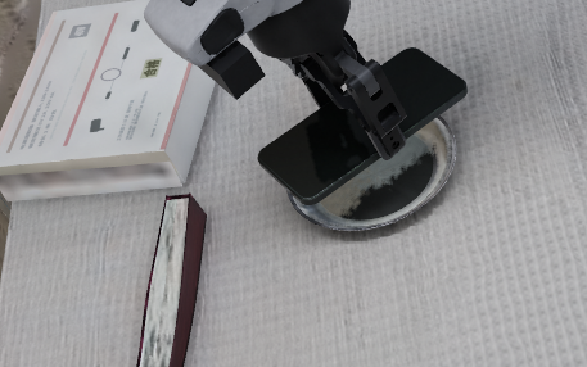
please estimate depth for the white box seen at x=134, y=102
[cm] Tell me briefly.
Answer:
Close to 110.0 cm.
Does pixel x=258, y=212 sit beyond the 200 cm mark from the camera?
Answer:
nope
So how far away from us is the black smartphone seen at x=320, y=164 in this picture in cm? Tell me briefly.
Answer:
Estimated at 95.1 cm.
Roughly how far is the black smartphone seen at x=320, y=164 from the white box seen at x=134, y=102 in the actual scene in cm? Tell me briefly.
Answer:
I'd say 22.2 cm.
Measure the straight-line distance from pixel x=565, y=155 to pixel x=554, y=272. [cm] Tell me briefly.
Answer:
About 11.0 cm.
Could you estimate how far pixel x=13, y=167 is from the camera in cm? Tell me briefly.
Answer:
Roughly 109.5 cm.
